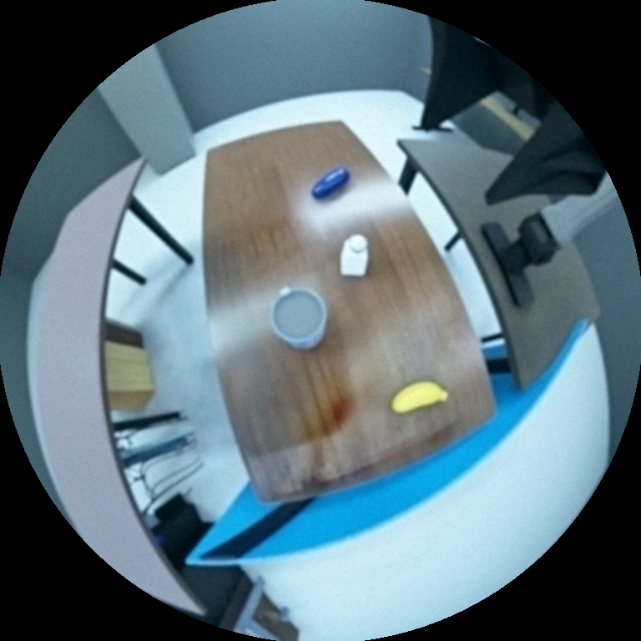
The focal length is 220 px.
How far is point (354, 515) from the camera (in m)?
0.28
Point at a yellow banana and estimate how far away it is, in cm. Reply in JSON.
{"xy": [403, 402], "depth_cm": 29.6}
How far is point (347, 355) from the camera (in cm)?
34.2
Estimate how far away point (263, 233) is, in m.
0.40
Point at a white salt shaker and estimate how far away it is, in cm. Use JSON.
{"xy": [355, 247], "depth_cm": 30.5}
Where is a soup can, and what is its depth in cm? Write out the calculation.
Pixel: (301, 317)
Edge pixels: (271, 315), (325, 315)
Size in pixels = 325 - 271 = 54 px
True size ≈ 6.7 cm
Depth = focal length × true size / size in pixels = 220 × 6.7 / 54 = 27.3 cm
